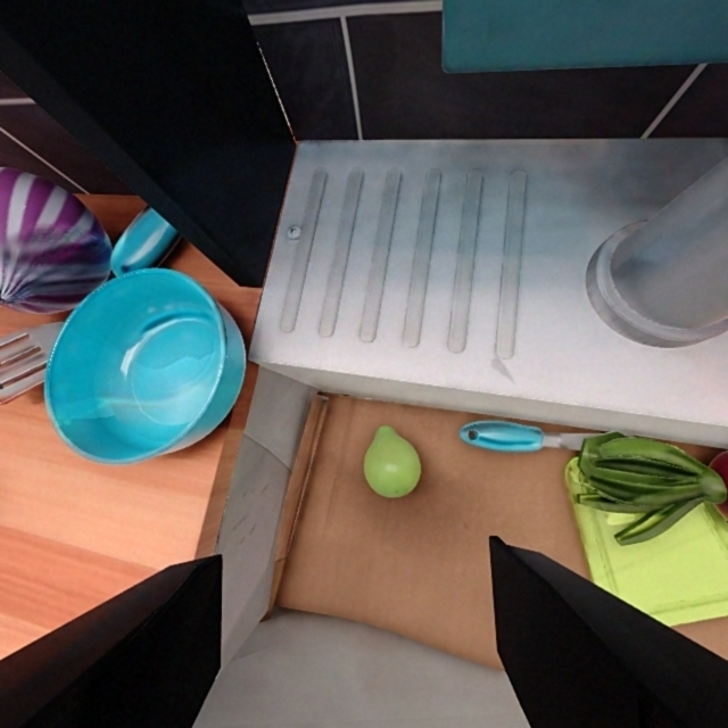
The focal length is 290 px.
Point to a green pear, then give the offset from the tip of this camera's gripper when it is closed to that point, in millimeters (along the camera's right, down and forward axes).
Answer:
(396,466), offset (20, 15, 119)

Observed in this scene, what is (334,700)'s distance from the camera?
13.9 cm

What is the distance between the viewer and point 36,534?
0.411ft

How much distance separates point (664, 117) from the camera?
0.116 meters

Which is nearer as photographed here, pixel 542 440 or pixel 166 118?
pixel 166 118

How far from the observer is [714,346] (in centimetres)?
10.4

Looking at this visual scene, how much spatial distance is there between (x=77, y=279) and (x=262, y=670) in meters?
0.205

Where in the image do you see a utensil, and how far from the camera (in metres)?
[504, 432], 0.187 metres

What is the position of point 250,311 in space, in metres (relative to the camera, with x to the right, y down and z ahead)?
(-0.051, -0.024, 0.134)

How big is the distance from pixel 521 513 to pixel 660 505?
69mm

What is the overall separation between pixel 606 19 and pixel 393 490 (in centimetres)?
19.6

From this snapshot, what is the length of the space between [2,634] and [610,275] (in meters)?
0.274

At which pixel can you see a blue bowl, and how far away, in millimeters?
(125, 357), 134 millimeters

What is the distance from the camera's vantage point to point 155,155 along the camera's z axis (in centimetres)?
7.7

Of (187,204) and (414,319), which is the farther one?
(414,319)

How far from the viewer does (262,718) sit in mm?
126

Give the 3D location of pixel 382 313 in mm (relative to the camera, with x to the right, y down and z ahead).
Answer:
(8, -22, 125)

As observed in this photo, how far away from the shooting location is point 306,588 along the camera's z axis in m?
0.201

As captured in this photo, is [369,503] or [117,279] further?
[369,503]

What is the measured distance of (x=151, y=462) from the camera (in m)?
0.125
